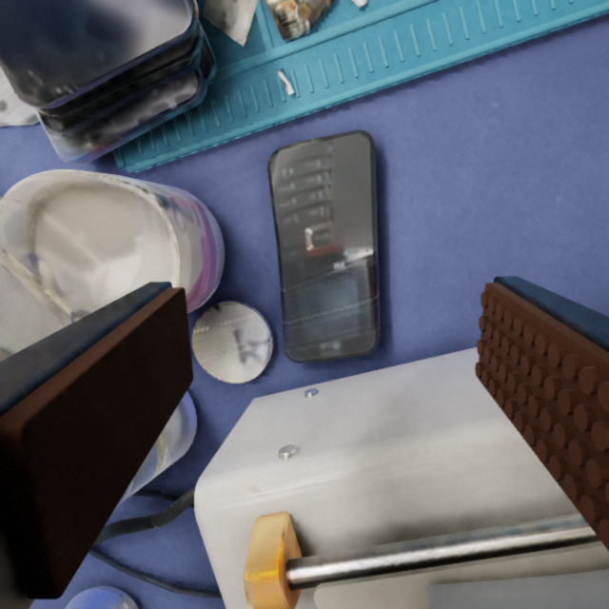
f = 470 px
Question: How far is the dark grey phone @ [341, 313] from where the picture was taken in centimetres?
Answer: 22.4

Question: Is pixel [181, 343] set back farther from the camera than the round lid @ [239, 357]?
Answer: no

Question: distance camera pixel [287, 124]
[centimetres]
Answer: 22.8

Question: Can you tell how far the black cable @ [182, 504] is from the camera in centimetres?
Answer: 22.1

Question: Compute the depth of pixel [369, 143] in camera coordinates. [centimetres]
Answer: 21.1

